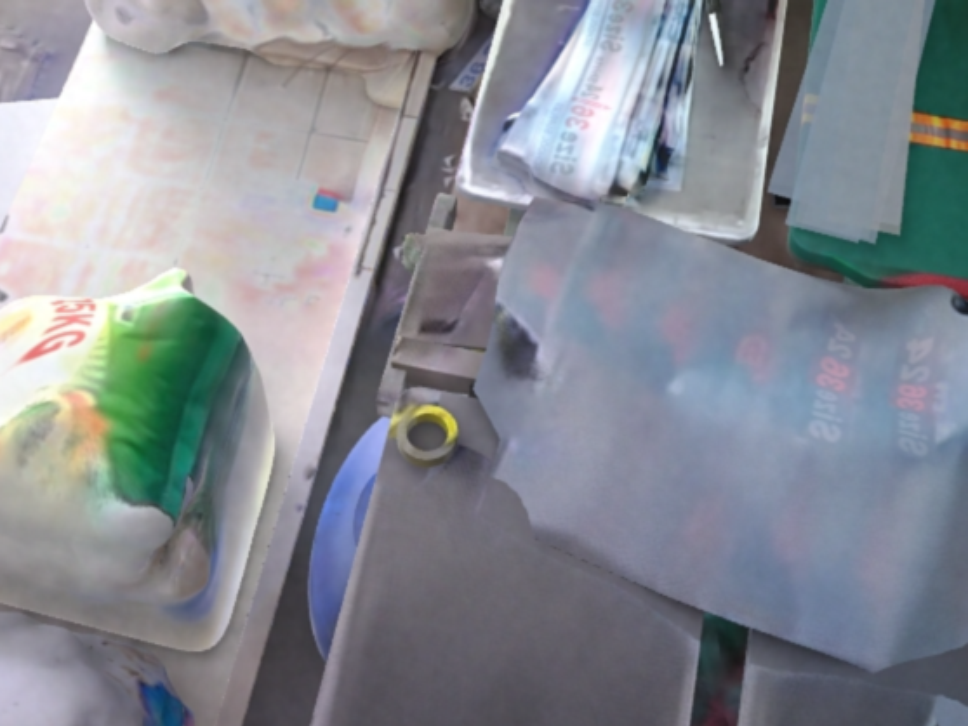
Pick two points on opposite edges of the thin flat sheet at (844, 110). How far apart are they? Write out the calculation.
Real span ≈ 9.5 cm
Opposite edges: (820, 105), (889, 119)
Span in pixels = √((889 - 820)² + (119 - 105)²) = 70 px
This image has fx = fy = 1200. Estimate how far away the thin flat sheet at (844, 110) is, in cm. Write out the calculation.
Distance from the camera = focal length · real span / span in pixels = 1200 · 9.5 / 70 = 162.9 cm
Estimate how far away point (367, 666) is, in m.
1.335
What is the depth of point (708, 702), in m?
1.831
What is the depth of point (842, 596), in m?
1.355
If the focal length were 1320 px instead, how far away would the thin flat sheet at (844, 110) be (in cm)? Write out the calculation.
Distance from the camera = focal length · real span / span in pixels = 1320 · 9.5 / 70 = 179.1 cm
